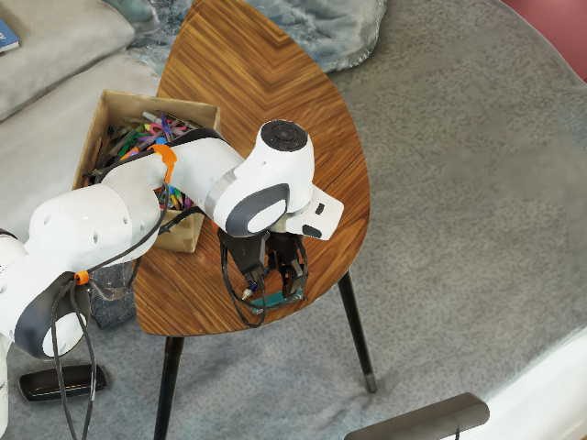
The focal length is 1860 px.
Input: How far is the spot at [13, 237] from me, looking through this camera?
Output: Depth: 8.1 feet.
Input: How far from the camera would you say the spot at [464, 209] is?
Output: Around 12.2 feet.
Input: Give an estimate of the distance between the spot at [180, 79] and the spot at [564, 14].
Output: Best guess: 5.3 feet.
